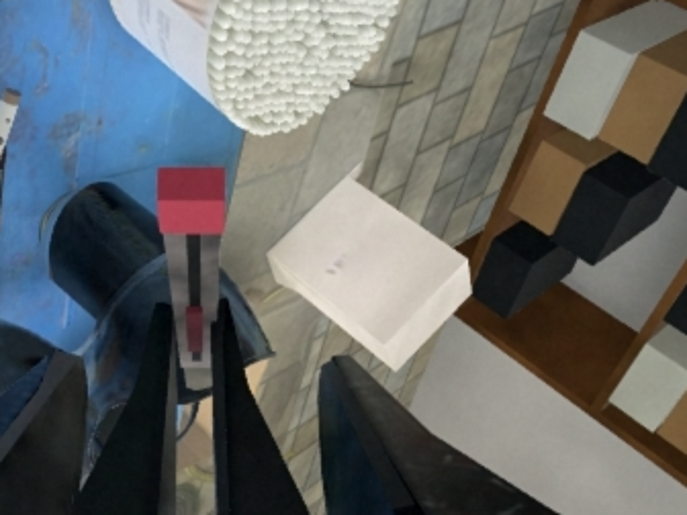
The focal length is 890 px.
Q: Check which of point x=254, y=25 and point x=90, y=368 is farther from the camera.
A. point x=90, y=368
B. point x=254, y=25
A: A.
Q: What's the camera depth reading for point x=264, y=39?
A. 12.8in
B. 2.8in
C. 6.0in
A: A.
Q: Distance between point x=354, y=19 and point x=264, y=39 please
A. 6.9in
B. 2.0in
C. 4.6in
D. 3.1in
A: B.
Q: Point x=473, y=505 — depth?
A. 23.1in
B. 3.5in
C. 6.5in
D. 12.3in
A: B.
Q: Tell me the distance between the camera and point x=144, y=456.
A. 16.6in
B. 8.2in
C. 33.4in
D. 67.1in
A: B.
Q: closer to camera: point x=354, y=19 or point x=211, y=307?
A. point x=211, y=307
B. point x=354, y=19
A: A.
